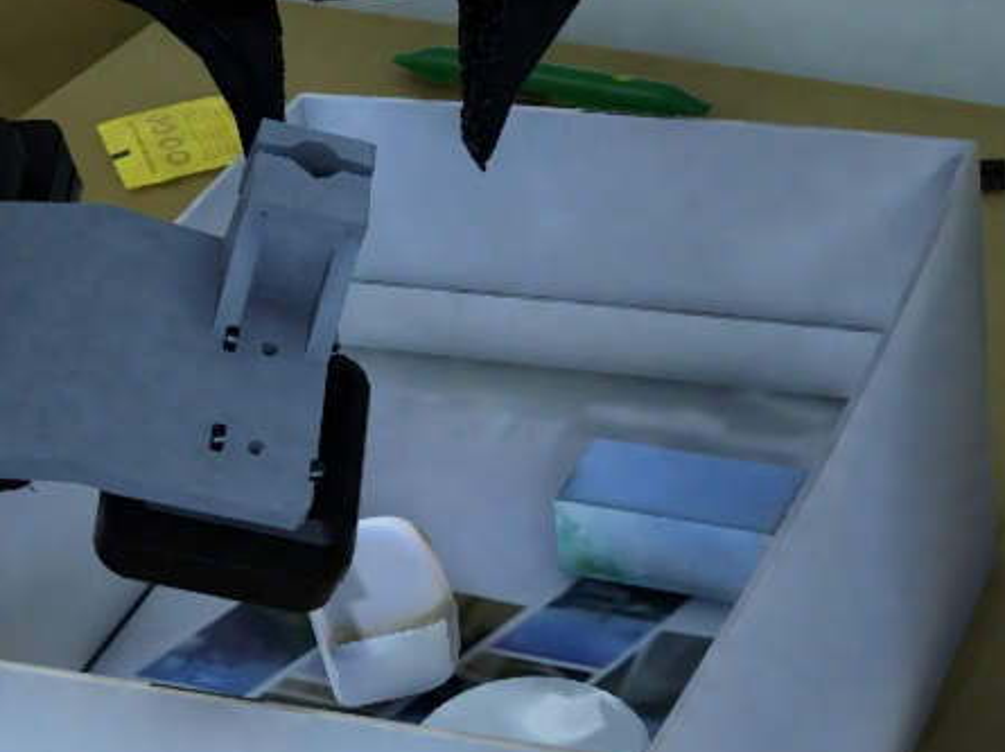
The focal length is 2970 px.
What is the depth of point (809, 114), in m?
1.192
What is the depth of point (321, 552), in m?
0.481
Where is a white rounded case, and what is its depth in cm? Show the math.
Pixel: (366, 619)
Endpoints: (314, 631), (449, 588)
Span in pixels = √((449 - 314)² + (631 - 588)²) = 142 px
Physical span ≈ 3.9 cm
Depth = focal length × physical span / span in pixels = 2970 × 3.9 / 142 = 81.6 cm
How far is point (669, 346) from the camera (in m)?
0.920
